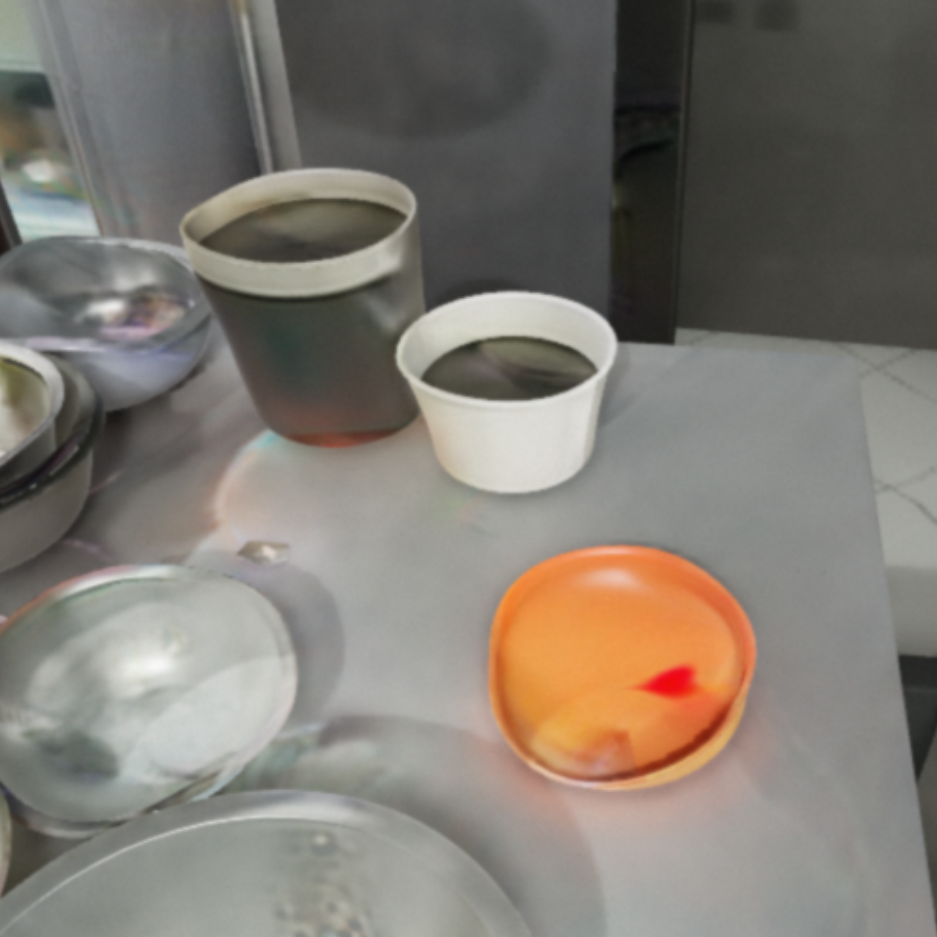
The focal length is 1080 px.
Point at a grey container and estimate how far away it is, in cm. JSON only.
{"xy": [310, 378], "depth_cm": 70.5}
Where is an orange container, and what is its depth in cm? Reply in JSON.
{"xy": [571, 641], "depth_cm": 61.9}
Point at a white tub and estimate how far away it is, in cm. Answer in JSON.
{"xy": [526, 367], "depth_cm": 74.2}
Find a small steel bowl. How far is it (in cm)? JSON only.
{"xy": [136, 645], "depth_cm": 58.2}
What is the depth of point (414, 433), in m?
0.772
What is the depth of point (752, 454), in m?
0.758
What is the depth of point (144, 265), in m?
0.852
